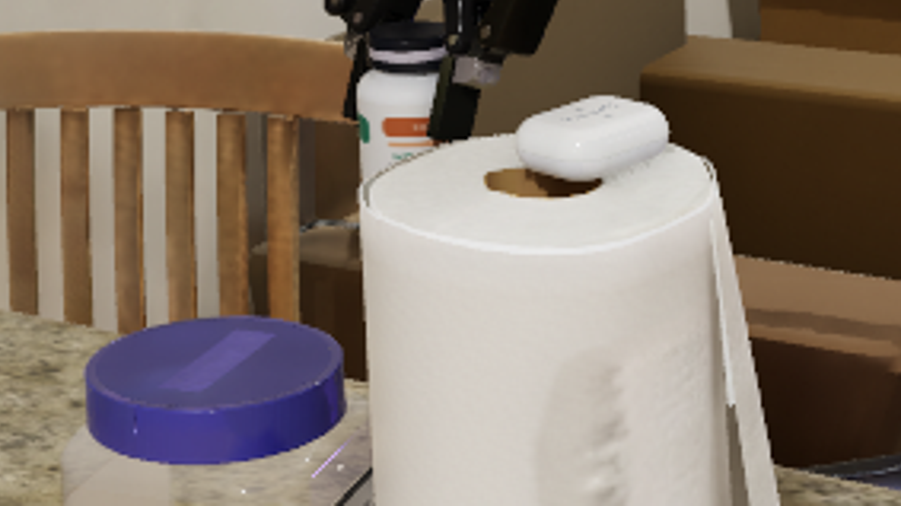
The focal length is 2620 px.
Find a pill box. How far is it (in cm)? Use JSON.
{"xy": [631, 135], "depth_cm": 103.4}
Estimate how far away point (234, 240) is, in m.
2.124
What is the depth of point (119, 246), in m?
2.153
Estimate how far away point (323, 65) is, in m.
2.072
